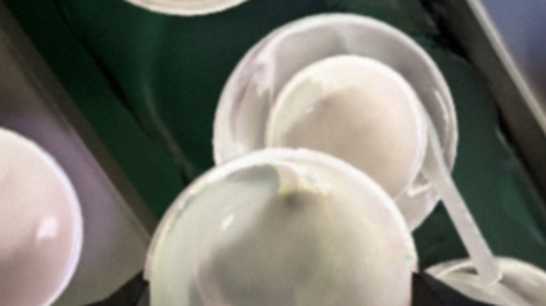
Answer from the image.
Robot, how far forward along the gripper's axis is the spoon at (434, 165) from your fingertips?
4.0 in
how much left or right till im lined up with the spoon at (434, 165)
3.1 in right
